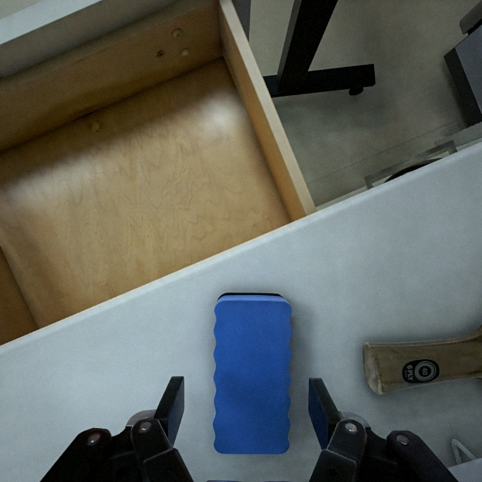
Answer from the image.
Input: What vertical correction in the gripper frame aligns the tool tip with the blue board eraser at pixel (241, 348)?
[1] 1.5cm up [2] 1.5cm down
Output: 1
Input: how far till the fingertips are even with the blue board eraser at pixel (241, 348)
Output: 1.8cm
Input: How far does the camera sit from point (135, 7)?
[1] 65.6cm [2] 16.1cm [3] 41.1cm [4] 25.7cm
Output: 4
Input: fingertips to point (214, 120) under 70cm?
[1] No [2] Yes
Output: 2
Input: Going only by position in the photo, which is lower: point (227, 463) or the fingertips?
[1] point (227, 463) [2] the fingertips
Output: 1
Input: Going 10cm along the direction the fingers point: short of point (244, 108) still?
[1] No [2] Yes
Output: 2
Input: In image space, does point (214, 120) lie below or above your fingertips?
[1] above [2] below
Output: 1
